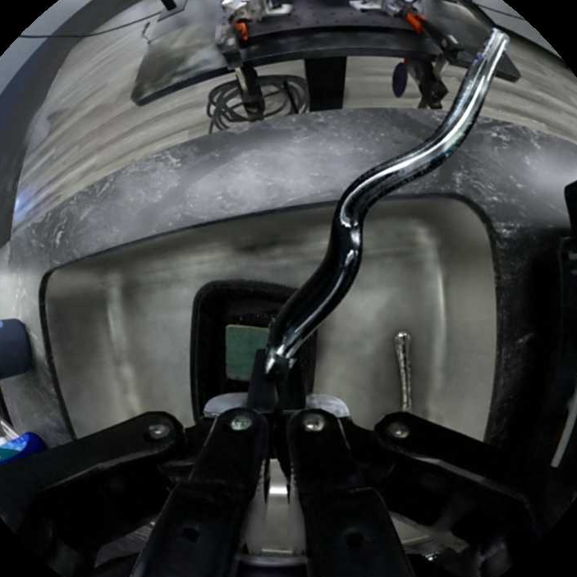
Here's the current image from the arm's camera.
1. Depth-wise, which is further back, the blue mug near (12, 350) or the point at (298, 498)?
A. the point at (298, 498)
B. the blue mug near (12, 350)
B
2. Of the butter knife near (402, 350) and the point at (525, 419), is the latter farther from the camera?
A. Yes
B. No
B
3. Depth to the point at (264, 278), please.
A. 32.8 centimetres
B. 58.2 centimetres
A
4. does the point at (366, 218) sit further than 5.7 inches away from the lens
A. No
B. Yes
B
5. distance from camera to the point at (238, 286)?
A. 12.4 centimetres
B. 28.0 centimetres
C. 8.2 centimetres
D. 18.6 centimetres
B
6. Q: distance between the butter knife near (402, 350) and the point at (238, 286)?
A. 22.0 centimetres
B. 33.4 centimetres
A
